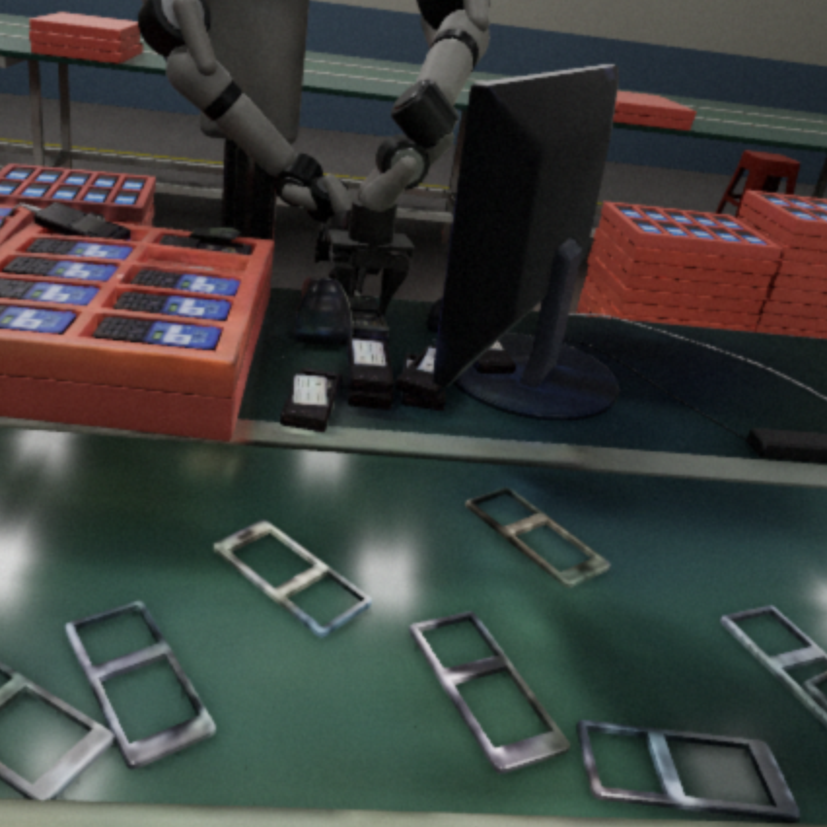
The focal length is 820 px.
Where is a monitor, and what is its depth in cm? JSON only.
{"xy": [506, 205], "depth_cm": 72.7}
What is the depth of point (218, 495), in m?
0.704
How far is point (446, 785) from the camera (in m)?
0.479
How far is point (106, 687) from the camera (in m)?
0.512
